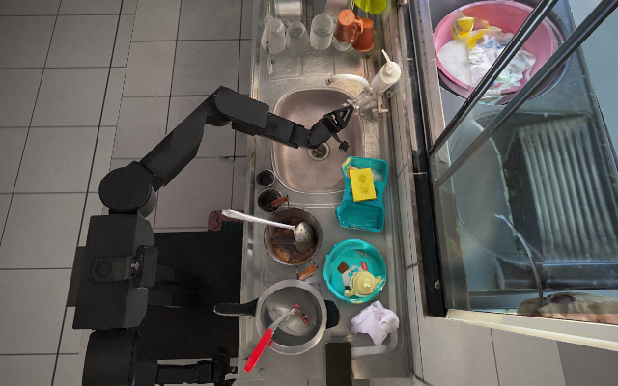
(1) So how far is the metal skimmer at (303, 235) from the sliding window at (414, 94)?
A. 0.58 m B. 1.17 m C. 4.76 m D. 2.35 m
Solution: A
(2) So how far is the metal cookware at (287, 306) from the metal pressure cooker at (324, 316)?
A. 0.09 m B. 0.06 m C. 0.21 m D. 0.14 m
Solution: D
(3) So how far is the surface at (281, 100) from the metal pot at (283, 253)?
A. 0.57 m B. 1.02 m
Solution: A
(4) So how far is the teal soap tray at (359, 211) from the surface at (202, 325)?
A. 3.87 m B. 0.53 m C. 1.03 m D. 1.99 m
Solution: C
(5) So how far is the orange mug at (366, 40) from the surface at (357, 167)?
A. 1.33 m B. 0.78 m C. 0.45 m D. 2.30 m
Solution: C
